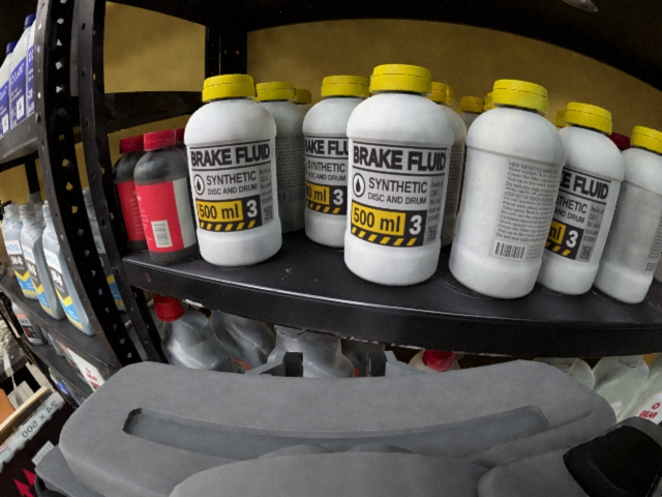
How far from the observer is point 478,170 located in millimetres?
175

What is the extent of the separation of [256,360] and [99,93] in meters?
0.367

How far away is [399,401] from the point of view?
93mm

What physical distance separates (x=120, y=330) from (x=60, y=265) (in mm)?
177

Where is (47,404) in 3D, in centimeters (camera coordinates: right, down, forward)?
(-49.2, 27.0, 27.8)

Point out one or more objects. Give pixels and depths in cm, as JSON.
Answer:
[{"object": "white bottle", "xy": [407, 197], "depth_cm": 17.9}]

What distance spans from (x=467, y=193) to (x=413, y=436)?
0.556ft

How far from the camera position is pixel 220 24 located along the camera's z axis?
13.76 inches

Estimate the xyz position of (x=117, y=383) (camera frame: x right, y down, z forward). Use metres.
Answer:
(-0.088, 0.055, 0.088)

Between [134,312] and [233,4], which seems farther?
[233,4]

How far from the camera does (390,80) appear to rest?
165mm

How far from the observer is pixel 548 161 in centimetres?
14.1

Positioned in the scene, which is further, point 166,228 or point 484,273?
point 166,228

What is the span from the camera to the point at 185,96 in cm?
35.3

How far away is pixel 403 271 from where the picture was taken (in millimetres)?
201

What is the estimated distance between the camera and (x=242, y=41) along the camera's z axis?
0.386 meters

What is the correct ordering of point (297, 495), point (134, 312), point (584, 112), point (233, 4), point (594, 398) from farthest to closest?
point (233, 4) → point (134, 312) → point (584, 112) → point (594, 398) → point (297, 495)

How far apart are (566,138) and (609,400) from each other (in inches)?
13.90
